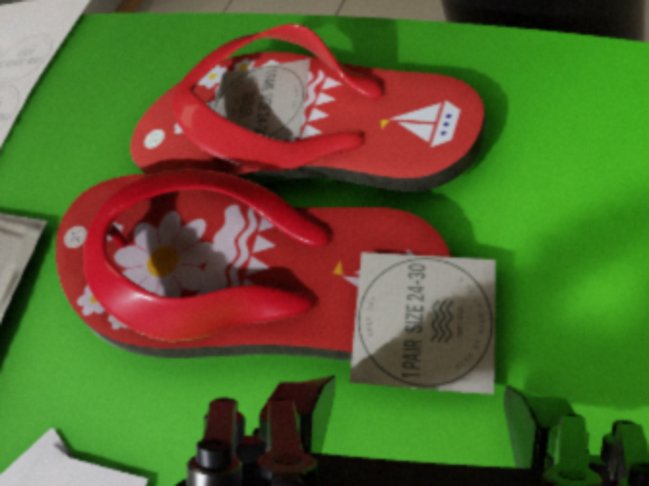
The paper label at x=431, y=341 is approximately 1.9 inches in width.
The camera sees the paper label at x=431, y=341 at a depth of 9.8 inches.
